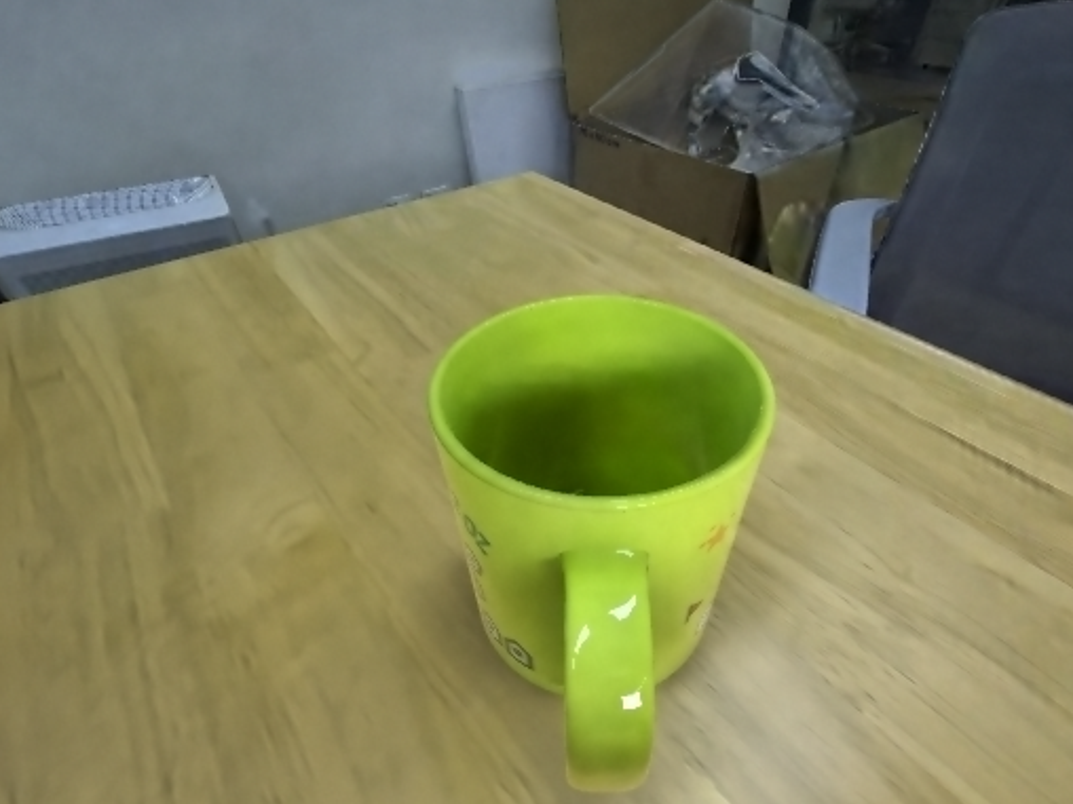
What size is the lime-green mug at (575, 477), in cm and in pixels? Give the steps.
Physical size ≈ 12.1 cm
Opposite edges: (511, 668), (637, 297)
Size in the image = sqrt((637 - 511)^2 + (668 - 297)^2) = 392 px
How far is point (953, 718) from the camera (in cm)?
16.8
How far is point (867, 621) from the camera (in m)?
0.192
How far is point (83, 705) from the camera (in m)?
0.173
